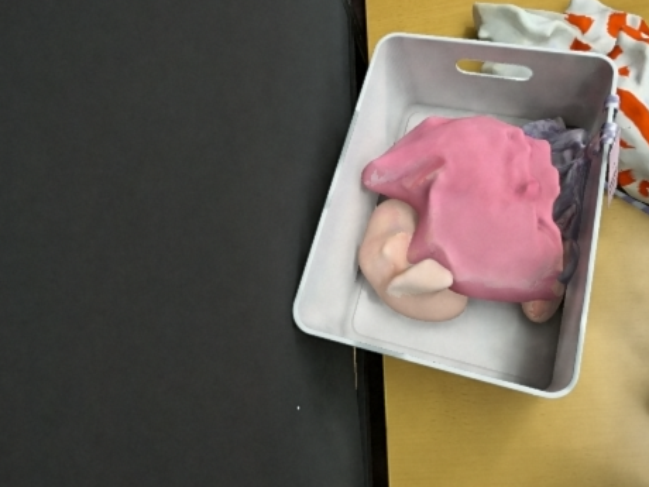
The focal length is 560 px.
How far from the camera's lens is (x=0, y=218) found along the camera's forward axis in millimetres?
239

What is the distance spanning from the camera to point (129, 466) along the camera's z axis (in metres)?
0.306

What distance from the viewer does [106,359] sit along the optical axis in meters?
0.295

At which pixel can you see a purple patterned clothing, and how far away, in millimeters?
(566, 151), 625 millimeters

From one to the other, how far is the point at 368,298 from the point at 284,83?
0.992ft

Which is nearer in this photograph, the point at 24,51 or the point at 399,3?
the point at 24,51

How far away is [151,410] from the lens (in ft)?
1.076

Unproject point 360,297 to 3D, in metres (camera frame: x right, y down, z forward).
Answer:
(0.050, 0.069, 0.757)

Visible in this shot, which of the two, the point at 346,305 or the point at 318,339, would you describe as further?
the point at 346,305

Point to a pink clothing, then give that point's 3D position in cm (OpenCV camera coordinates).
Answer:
(473, 165), at (16.9, -8.8, 61.4)

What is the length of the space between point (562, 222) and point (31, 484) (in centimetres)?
55.2

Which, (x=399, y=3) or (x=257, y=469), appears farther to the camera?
(x=399, y=3)

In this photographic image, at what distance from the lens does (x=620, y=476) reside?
61.5cm

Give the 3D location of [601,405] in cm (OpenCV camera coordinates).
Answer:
(32.0, 18.6, 63.9)

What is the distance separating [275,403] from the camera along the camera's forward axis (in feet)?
1.825

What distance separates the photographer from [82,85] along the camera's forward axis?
0.290 metres

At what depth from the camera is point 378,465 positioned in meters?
1.378

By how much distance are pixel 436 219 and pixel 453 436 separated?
0.852 feet

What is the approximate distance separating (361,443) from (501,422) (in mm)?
198
